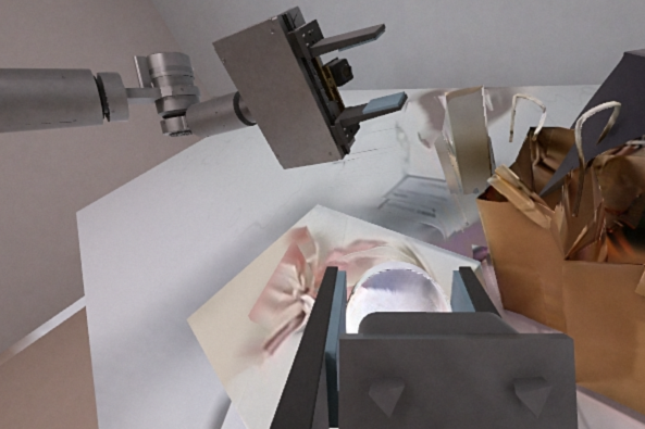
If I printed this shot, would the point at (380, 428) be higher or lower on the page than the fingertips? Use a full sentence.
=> In the shot, the point at (380, 428) appears lower than the fingertips.
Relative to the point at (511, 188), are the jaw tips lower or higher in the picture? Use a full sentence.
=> The jaw tips are lower in the picture.
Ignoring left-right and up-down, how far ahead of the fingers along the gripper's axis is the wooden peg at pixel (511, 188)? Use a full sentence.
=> The wooden peg at pixel (511, 188) lies ahead of the gripper tips, along the gripper axis, by 5.6 in.
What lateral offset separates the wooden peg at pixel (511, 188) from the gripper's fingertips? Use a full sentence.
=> The TCP must translate sideways to align with the wooden peg at pixel (511, 188), by 3.8 in to the right.
